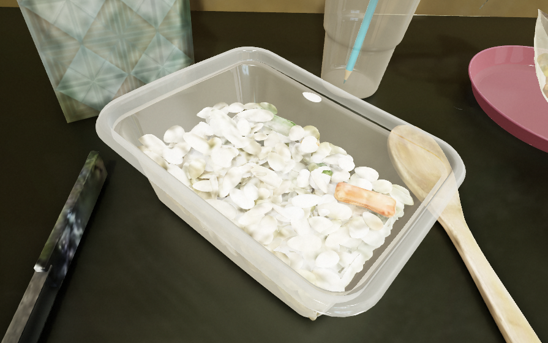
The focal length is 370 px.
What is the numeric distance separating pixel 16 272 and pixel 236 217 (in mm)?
130

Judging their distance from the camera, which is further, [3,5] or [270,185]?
[3,5]

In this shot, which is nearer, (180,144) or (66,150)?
(180,144)

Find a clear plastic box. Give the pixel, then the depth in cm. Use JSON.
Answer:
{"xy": [189, 99], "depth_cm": 25.5}

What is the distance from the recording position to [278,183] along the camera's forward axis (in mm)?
233

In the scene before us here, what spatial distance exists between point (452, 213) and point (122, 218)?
22.6 cm

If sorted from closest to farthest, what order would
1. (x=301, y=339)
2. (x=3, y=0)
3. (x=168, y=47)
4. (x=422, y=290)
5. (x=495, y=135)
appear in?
(x=301, y=339) < (x=422, y=290) < (x=168, y=47) < (x=495, y=135) < (x=3, y=0)

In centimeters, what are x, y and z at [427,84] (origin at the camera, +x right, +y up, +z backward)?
(16.2, 9.2, -39.1)

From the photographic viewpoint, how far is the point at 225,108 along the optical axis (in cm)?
27.0

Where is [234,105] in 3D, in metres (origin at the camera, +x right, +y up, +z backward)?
(-0.029, 0.049, -0.273)

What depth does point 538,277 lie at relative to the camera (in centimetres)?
24.0

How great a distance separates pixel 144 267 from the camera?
8.79 inches

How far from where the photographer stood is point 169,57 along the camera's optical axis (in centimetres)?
31.2

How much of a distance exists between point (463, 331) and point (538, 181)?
0.538 feet

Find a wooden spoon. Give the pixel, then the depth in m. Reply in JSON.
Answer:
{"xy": [513, 316], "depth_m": 0.211}

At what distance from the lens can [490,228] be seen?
26.4 cm

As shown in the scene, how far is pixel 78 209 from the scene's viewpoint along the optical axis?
8.83 inches

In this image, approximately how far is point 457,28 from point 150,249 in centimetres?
47.9

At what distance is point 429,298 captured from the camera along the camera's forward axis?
224 millimetres
